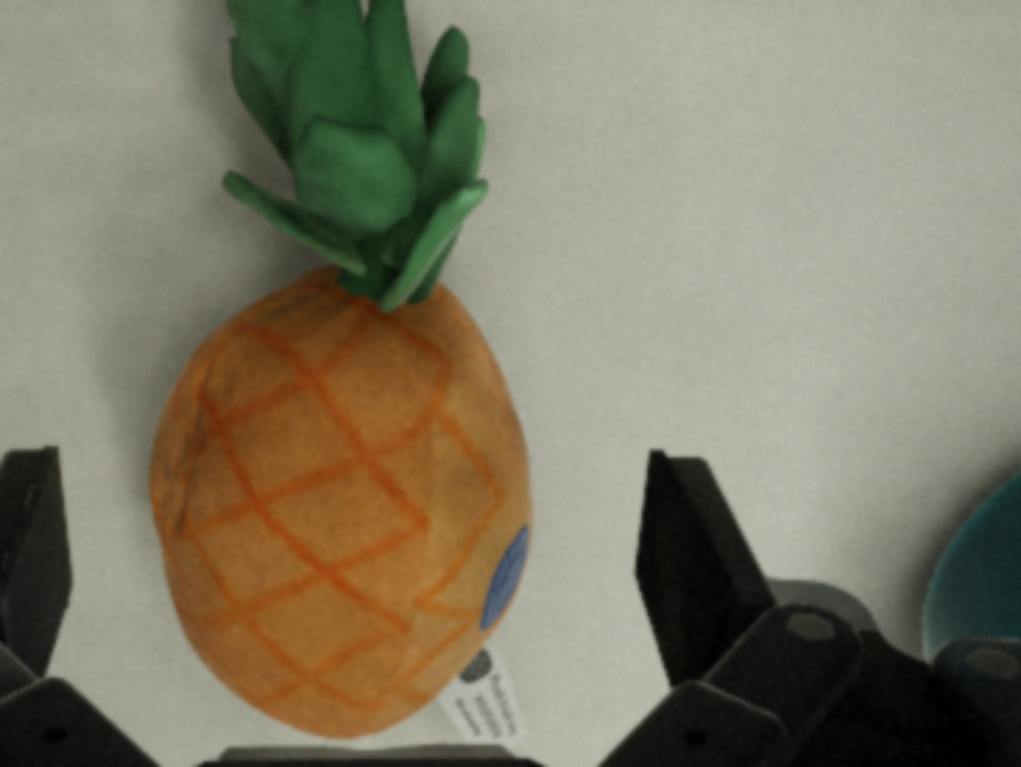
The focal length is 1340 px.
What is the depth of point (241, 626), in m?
0.269
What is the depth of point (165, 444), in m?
0.285
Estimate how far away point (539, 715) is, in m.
0.373
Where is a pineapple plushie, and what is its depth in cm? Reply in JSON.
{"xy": [352, 375], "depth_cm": 25.2}
